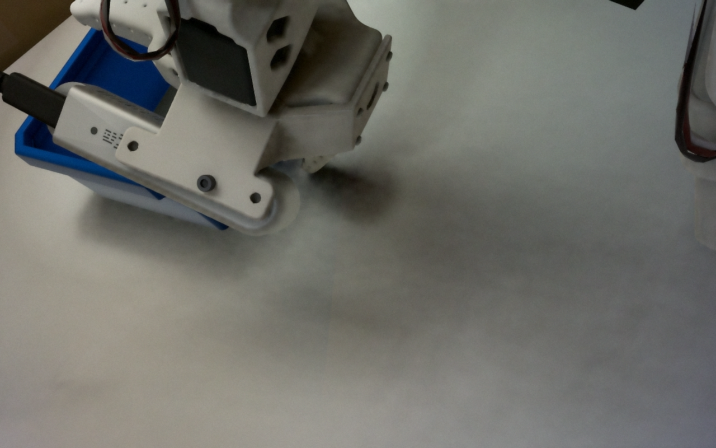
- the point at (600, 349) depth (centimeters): 24
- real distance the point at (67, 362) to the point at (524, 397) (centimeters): 21
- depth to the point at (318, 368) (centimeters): 28
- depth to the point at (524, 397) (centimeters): 24
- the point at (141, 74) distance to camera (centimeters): 39
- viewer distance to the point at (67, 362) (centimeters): 33
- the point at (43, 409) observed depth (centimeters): 32
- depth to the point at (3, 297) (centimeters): 37
